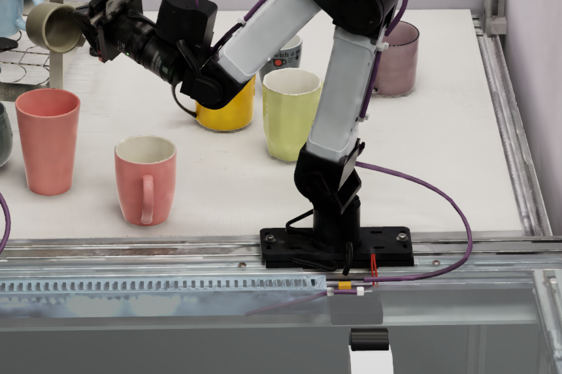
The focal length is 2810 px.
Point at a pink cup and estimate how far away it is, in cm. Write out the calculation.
Position in the image: (151, 183)
Edge pixels: (145, 135), (145, 226)
Size in pixels = 226 − 135 = 91 px
Actual size ≈ 12.5 cm
Distance from the camera = focal length × actual size ÷ size in pixels = 2810 × 12.5 ÷ 91 = 386.0 cm
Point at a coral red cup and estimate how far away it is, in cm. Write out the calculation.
Position in the image: (42, 125)
Edge pixels: (47, 88), (47, 195)
Size in pixels = 195 − 88 = 107 px
Actual size ≈ 14.7 cm
Distance from the camera = focal length × actual size ÷ size in pixels = 2810 × 14.7 ÷ 107 = 386.0 cm
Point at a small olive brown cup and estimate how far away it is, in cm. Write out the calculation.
Position in the image: (47, 30)
Edge pixels: (45, 2), (62, 54)
Size in pixels = √((62 − 45)² + (54 − 2)²) = 55 px
Actual size ≈ 7.5 cm
Distance from the camera = focal length × actual size ÷ size in pixels = 2810 × 7.5 ÷ 55 = 383.2 cm
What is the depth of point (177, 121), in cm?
406.2
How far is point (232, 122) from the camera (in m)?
4.03
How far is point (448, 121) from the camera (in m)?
4.09
